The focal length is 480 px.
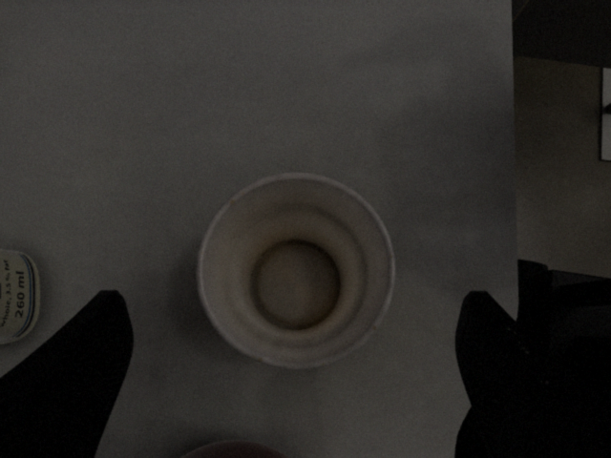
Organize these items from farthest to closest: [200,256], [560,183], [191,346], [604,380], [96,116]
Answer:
[560,183] > [604,380] > [96,116] > [191,346] > [200,256]

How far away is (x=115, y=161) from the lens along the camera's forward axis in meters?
0.272

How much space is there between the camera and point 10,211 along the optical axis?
26.5cm

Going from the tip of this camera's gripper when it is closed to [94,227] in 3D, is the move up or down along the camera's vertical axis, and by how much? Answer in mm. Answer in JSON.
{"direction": "up", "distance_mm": 25}

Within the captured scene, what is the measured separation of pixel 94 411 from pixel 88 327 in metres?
0.022

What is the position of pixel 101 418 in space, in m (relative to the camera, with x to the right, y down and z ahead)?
(-0.053, 0.049, 0.124)

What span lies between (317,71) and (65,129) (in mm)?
150

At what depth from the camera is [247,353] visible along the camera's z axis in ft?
0.549

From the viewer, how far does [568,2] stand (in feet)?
2.455

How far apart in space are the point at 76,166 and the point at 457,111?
0.222m

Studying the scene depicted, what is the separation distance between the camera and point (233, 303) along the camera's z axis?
0.199 m

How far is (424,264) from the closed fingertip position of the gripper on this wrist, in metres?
0.143

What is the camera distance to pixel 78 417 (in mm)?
112

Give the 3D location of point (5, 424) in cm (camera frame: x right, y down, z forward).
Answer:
(-5.4, 3.5, 8.7)

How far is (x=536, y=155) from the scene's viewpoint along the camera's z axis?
42.39 inches

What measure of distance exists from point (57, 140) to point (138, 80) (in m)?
0.058

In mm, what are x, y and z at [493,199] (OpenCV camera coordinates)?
(107, -17, 273)

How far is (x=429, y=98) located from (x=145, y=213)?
17.7 centimetres

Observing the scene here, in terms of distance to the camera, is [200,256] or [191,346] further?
[191,346]

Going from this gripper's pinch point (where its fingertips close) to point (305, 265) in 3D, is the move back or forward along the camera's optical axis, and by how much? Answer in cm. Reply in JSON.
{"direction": "forward", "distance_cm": 11.3}

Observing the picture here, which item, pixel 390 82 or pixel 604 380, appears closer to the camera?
pixel 390 82

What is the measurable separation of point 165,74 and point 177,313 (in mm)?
139

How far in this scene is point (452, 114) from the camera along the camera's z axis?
0.927 feet

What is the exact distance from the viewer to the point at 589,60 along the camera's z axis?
88.5 centimetres

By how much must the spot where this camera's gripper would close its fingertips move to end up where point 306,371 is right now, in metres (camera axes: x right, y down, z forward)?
(0.004, 0.051, 0.113)

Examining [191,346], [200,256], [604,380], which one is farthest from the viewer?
[604,380]

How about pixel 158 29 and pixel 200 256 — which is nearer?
pixel 200 256
